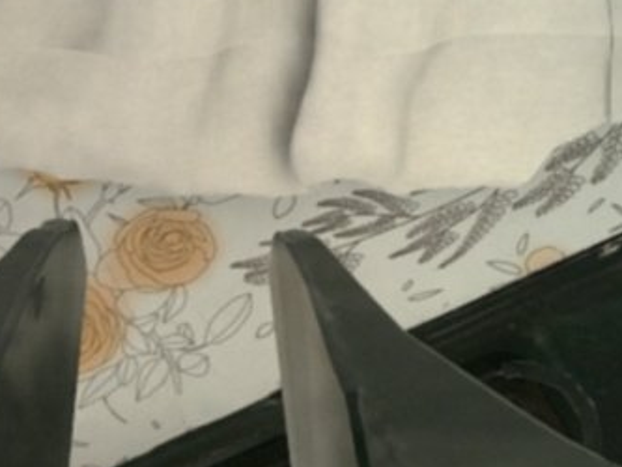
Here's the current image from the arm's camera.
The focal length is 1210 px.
depth check: the spot at pixel column 432, row 305 vs the spot at pixel column 361, row 81, which is farther
the spot at pixel column 432, row 305

how about the spot at pixel column 4, row 283, is it farther than 60 millimeters from the camera
yes

In this image, which is closer: the spot at pixel column 36, row 353 or the spot at pixel column 611, row 284?
the spot at pixel column 36, row 353

What is the depth value of the spot at pixel column 337, row 430?
approximately 101 millimeters

How far would I have to move to get from the spot at pixel column 432, row 305 to the spot at pixel column 36, row 353 in a straight line?
approximately 233 millimeters

Depth estimate for the spot at pixel column 520, row 466, please.
approximately 80 millimeters

Length of the straight line joining the spot at pixel column 337, row 430 and the spot at pixel column 4, row 283?
approximately 39 millimeters

